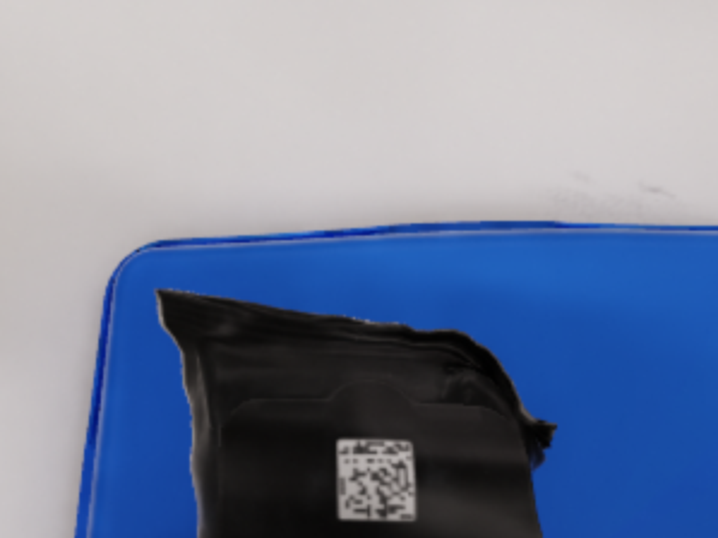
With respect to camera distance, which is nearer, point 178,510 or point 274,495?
point 274,495

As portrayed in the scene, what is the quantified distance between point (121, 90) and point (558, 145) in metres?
0.219

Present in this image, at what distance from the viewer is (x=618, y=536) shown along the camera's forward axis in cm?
18.8

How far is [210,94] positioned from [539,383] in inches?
8.07

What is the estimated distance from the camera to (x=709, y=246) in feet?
0.698

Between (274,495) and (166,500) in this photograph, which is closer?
(274,495)

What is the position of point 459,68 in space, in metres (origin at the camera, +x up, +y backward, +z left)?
(0.105, -0.317, -0.050)

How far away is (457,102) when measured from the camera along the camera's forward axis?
1.022ft

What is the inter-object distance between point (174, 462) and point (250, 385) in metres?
0.079

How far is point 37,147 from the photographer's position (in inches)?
11.24

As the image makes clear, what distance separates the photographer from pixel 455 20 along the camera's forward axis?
0.324 metres

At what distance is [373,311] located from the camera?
197 millimetres

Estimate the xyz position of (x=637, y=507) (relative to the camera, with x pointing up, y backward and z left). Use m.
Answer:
(-0.064, -0.190, -0.075)

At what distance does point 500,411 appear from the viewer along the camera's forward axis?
123 millimetres

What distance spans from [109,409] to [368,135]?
0.178 m

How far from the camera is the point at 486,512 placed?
0.114 m

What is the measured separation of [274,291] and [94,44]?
0.199 meters

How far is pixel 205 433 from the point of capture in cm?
11.9

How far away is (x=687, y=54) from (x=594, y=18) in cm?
5.0

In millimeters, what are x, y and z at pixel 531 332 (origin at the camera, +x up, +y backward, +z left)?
(-18, -200, -51)
